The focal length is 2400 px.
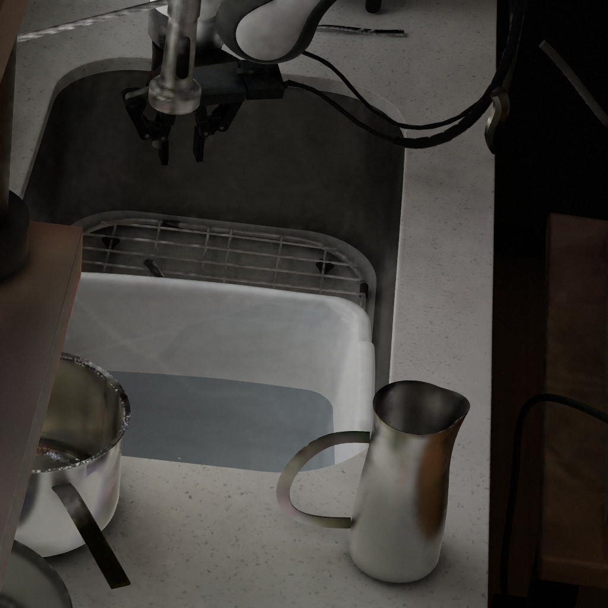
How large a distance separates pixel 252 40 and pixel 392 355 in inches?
13.76

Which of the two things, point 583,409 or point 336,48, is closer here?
point 583,409

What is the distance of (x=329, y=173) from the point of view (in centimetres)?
284.0

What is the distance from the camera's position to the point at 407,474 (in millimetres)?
2018

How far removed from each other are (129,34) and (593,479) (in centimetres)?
77.3

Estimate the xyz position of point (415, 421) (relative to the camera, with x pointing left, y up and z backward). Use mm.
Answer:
(-97, -101, -2071)

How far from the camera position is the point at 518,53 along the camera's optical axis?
3811mm

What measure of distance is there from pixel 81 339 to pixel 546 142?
156.7cm

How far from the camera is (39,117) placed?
264.3 centimetres

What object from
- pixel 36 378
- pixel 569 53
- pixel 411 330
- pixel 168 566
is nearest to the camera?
pixel 36 378

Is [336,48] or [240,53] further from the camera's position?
[336,48]

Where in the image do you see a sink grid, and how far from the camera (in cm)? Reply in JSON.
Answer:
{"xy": [169, 224], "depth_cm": 287.0}

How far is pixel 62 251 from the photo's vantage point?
1.52 meters

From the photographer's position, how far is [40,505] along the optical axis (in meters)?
2.02

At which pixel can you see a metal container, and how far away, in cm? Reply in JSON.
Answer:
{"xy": [397, 510], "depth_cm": 203.8}

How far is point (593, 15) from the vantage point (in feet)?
12.34

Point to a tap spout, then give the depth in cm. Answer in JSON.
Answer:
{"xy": [173, 97], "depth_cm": 235.3}

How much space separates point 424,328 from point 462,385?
9.5 cm

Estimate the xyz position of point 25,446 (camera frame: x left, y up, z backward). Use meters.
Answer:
(0.158, -0.081, -1.360)

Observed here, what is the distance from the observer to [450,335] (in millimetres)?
2388

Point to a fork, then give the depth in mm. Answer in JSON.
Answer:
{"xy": [393, 33], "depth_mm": 2858}
